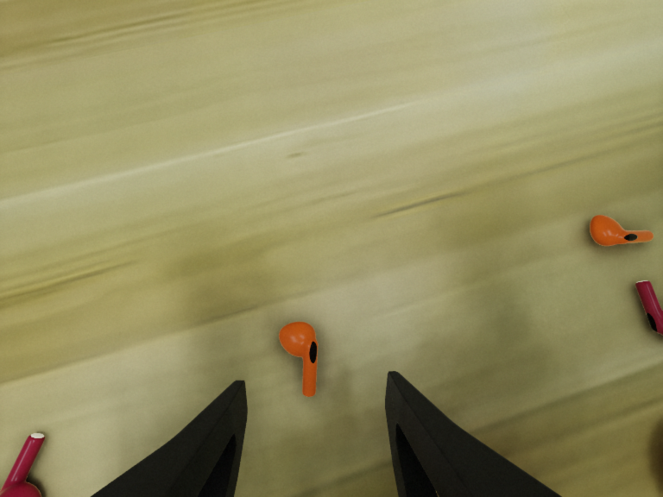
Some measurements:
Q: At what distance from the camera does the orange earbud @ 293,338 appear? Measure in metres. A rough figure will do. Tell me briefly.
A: The camera is 0.15 m from the orange earbud @ 293,338.
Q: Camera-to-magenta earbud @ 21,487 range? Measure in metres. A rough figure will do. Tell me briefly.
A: It's about 0.14 m away.
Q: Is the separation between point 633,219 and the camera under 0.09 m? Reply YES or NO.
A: NO
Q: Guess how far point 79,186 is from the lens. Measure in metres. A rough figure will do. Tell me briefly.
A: 0.18 m from the camera.
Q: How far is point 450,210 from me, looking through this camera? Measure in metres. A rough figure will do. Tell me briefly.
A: Point 450,210 sits about 0.18 m away.
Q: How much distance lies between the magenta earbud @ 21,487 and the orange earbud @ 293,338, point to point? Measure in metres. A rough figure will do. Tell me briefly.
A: About 0.12 m apart.
